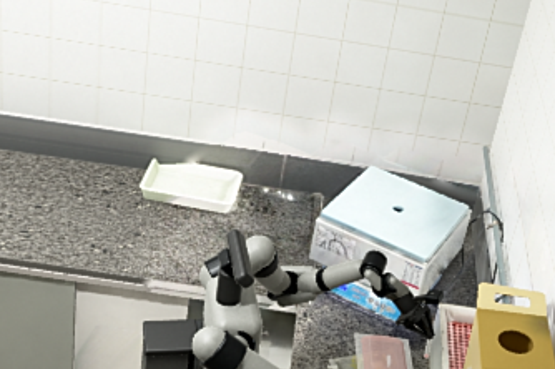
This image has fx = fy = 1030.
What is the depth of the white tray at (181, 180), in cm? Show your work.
Actual size ≈ 32.1 cm
Opposite edges: (144, 177), (237, 193)
Apparent size = sqrt((237 - 144)^2 + (193 - 177)^2) = 94 px
Distance = focal length * actual size / apparent size = 1030 * 32.1 / 94 = 351.7 cm
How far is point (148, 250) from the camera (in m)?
3.270
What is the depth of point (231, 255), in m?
2.366
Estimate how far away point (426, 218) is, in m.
3.165
